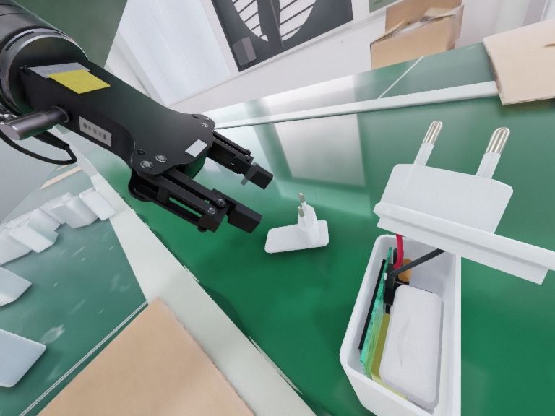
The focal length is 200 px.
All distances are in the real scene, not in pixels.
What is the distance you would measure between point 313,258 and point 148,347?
0.458 ft

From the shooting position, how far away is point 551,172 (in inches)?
6.02

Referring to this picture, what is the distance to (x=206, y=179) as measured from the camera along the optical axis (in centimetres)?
40.4

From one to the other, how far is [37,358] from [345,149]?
0.40m

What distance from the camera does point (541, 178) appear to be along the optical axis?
0.499ft

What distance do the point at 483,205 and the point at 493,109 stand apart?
0.30 metres

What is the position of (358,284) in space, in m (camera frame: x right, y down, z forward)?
(0.056, 0.053, 0.139)

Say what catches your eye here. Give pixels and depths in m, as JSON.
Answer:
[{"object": "white plug", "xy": [314, 237], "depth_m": 0.166}, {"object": "empty white casing", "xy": [95, 206], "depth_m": 0.391}]

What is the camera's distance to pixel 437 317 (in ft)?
0.22

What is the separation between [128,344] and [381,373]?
18.1cm

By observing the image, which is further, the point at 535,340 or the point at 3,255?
the point at 3,255

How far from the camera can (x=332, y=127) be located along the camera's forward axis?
0.39 meters

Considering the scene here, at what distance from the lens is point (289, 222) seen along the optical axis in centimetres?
21.4

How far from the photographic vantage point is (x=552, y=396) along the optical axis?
79mm

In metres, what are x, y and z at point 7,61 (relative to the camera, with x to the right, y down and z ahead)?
(-0.136, -0.074, 0.101)

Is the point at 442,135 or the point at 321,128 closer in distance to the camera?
the point at 442,135

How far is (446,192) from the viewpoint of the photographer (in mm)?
67

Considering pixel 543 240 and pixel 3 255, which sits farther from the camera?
pixel 3 255
